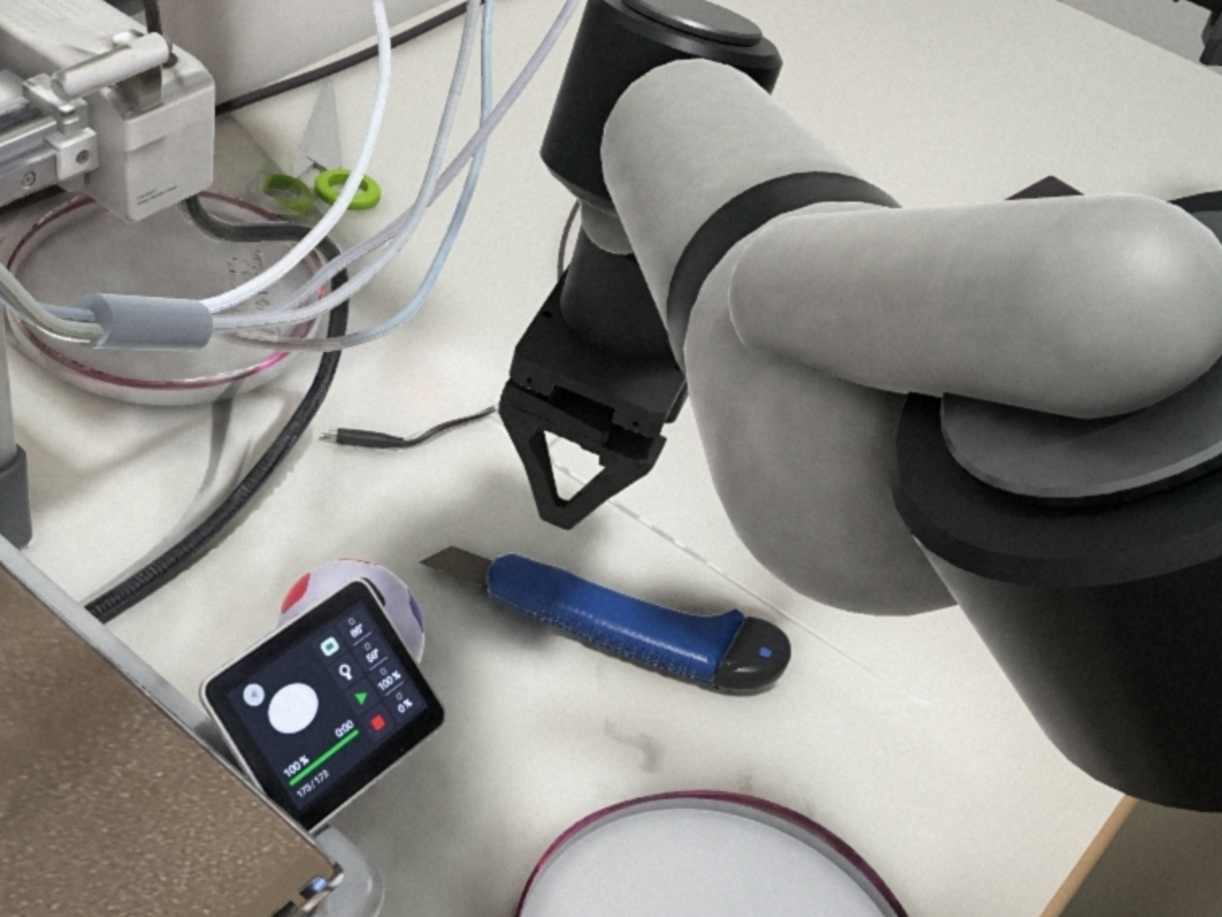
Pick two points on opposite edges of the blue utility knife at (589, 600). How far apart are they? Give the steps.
True size ≈ 17.3 cm
Edge pixels: (444, 549), (785, 669)
Size in the image = √((785 - 444)² + (669 - 549)²) = 361 px
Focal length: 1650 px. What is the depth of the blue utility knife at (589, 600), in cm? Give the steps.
Depth = focal length × true size / size in the image = 1650 × 17.3 / 361 = 79.1 cm
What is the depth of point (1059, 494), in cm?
24.5
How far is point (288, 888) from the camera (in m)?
0.58
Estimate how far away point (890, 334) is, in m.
0.28
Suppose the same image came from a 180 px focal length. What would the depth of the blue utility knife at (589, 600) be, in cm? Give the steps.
Depth = focal length × true size / size in the image = 180 × 17.3 / 361 = 8.6 cm
